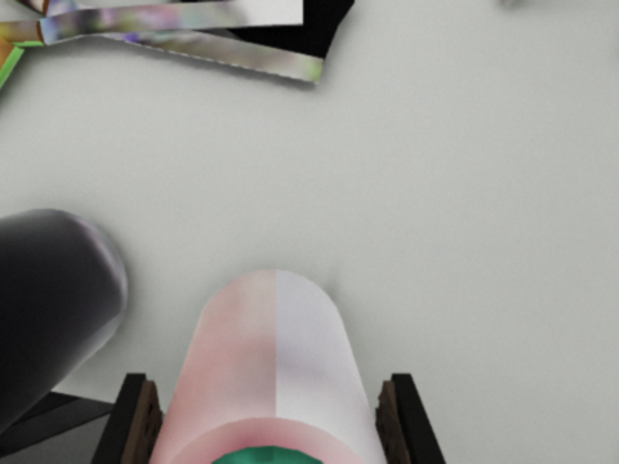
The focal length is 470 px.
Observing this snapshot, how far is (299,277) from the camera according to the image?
170mm

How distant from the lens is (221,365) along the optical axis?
9.9 cm

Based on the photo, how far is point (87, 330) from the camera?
152mm

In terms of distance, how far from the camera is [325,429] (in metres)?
0.082

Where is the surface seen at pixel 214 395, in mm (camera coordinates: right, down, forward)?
(-18, 31, 87)

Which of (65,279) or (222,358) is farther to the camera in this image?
(65,279)

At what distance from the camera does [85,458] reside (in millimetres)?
674

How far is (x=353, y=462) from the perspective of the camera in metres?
0.083

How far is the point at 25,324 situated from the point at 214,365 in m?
0.056

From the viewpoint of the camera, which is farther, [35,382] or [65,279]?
[65,279]

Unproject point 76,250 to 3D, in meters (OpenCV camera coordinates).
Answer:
(-0.082, 0.007, 0.159)

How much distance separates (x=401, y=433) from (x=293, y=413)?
0.025 metres

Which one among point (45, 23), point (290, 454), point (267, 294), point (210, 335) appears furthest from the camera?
point (45, 23)

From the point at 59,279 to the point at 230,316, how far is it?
0.057 metres

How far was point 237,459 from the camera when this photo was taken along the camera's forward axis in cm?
7.8

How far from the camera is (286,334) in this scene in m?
0.113

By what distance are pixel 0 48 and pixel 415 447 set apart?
192 mm

